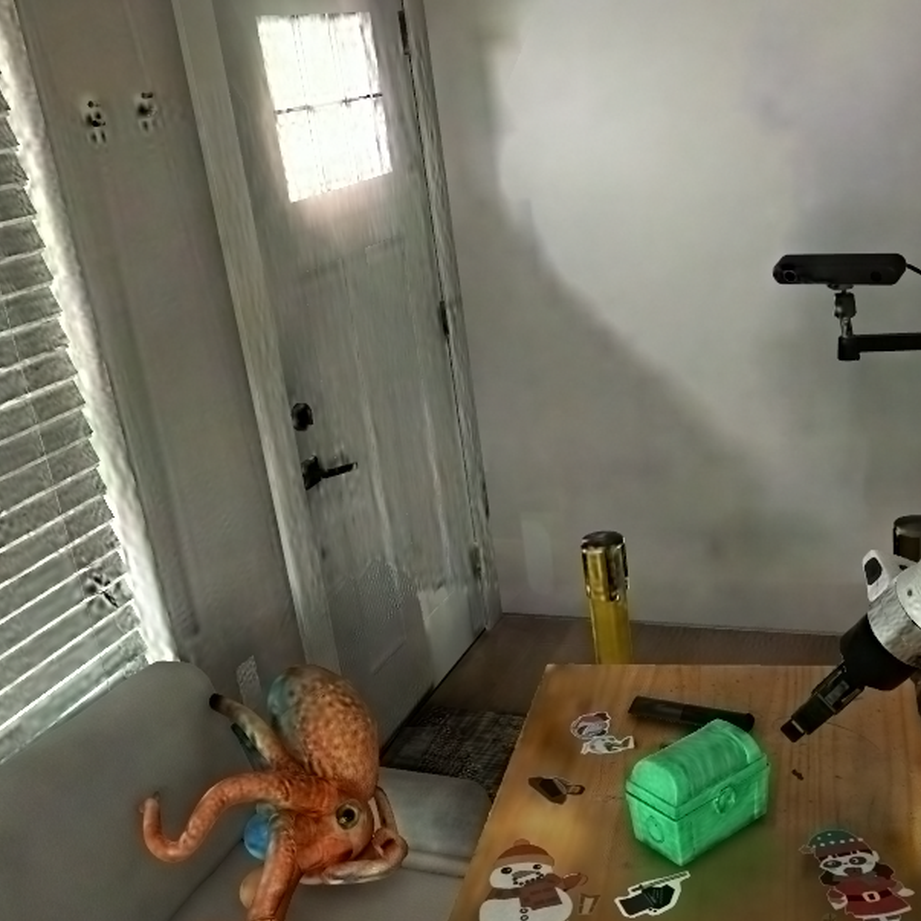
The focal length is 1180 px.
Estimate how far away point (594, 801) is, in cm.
132.6
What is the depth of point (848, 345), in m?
1.558
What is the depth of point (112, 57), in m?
2.137
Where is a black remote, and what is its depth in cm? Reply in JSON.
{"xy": [669, 712], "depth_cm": 145.8}
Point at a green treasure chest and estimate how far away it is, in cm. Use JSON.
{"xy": [723, 788], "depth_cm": 120.9}
